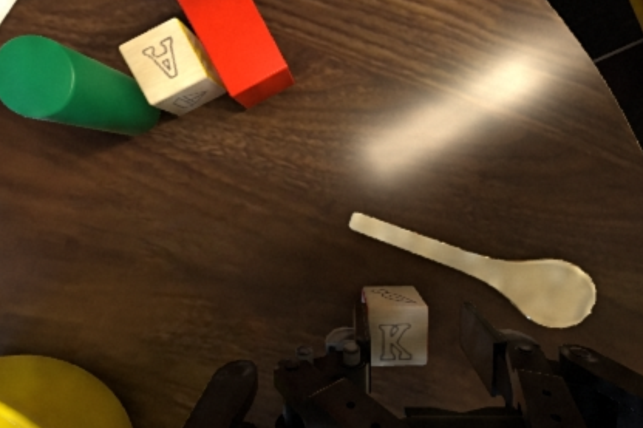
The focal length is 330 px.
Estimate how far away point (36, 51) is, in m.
0.116
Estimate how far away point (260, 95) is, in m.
0.165
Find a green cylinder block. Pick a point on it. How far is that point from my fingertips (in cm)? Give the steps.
Where the fingertips would meet: pixel (409, 321), depth ~ 16.3 cm
Green cylinder block: pixel (62, 90), depth ~ 11.7 cm
Forward = object depth - fingertip depth = 11.7 - 16.3 = -4.6 cm
Right of the fingertips ~ -13.3 cm
Down from the fingertips ~ -10.0 cm
Distance = sqrt(forward**2 + right**2 + down**2) = sqrt((-4.6)**2 + (-13.3)**2 + (-10.0)**2) = 17.3 cm
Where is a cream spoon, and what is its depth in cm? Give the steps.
Position in the image: (544, 303)
Opposite edges: (349, 225), (591, 305)
Apparent size = sqrt((591 - 349)**2 + (305 - 225)**2) = 255 px
Actual size ~ 14.5 cm
Depth = focal length * actual size / apparent size = 330 * 14.5 / 255 = 18.8 cm
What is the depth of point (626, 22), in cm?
112.9
